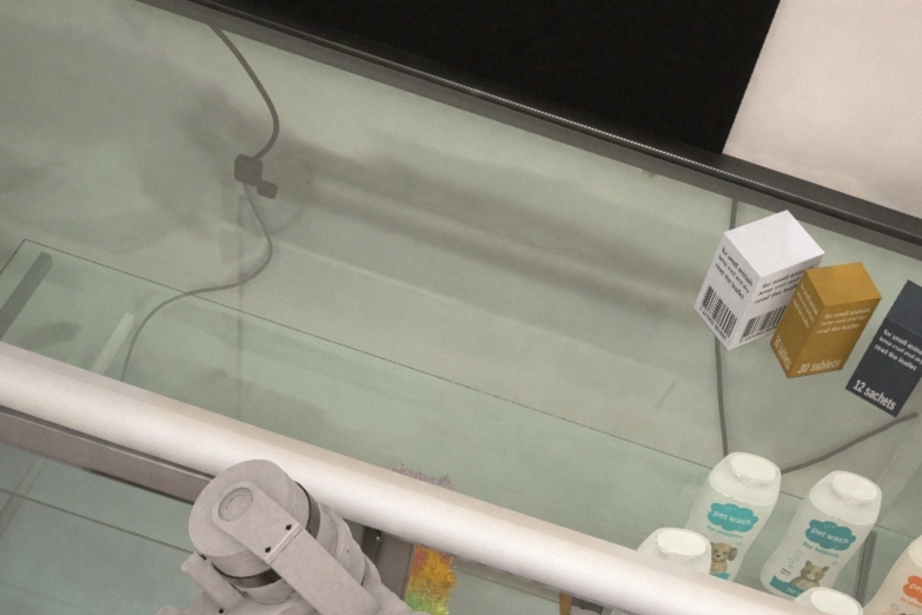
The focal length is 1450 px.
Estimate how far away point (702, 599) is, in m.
1.223
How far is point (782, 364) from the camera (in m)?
1.413
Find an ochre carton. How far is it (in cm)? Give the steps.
Position in the image: (837, 315)
Endpoints: (790, 378), (855, 262)
Size in pixels = sqrt((855 - 790)^2 + (378 - 262)^2) = 133 px
True size: about 12.8 cm
Depth = focal length * true size / size in pixels = 1450 * 12.8 / 133 = 139.5 cm
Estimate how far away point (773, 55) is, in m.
1.477
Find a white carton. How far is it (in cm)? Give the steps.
Position in the image: (744, 275)
Endpoints: (714, 334), (793, 216)
Size in pixels = sqrt((793 - 714)^2 + (334 - 216)^2) = 142 px
True size: about 13.6 cm
Depth = focal length * true size / size in pixels = 1450 * 13.6 / 142 = 138.9 cm
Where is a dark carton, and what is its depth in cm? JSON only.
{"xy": [904, 346], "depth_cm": 134.3}
